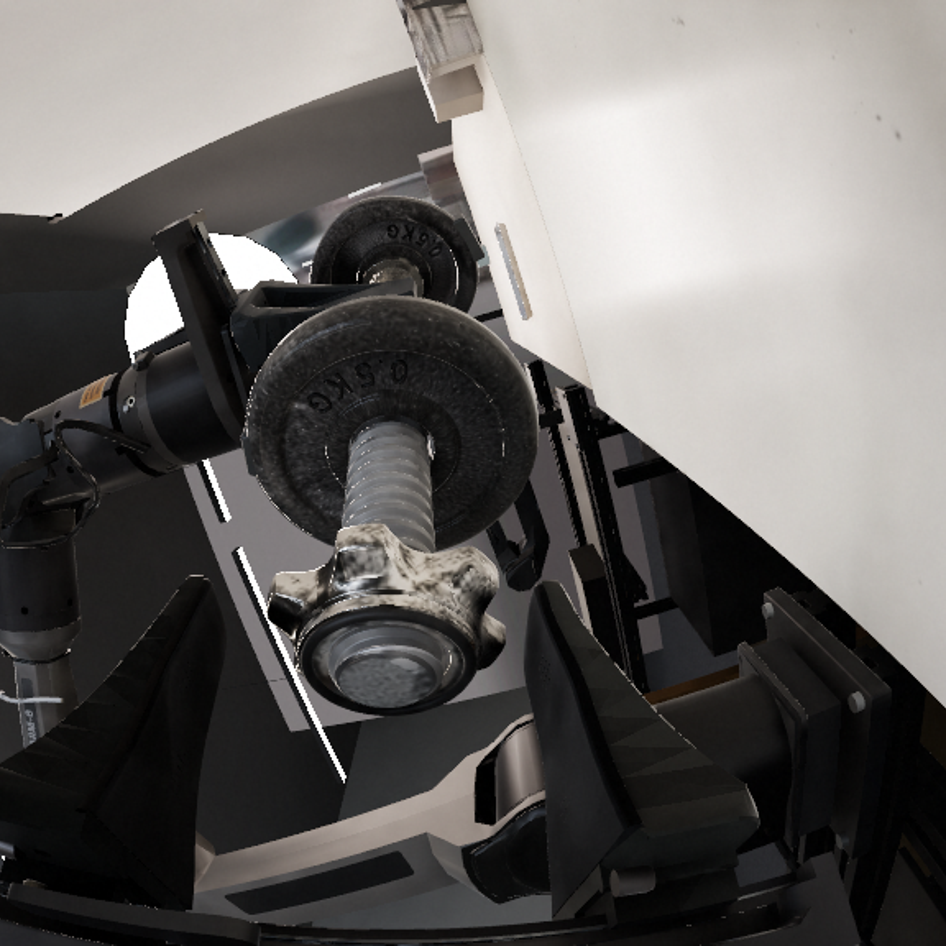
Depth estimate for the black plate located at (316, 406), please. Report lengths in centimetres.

About 18.3 cm.

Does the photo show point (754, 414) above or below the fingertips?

Above.

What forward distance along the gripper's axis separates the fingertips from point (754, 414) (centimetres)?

About 18.1 cm.

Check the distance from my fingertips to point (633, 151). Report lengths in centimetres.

About 37.6 cm.

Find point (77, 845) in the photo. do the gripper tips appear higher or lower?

Higher.

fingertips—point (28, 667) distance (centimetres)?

About 27.2 cm.

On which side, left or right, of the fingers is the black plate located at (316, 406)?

Left.

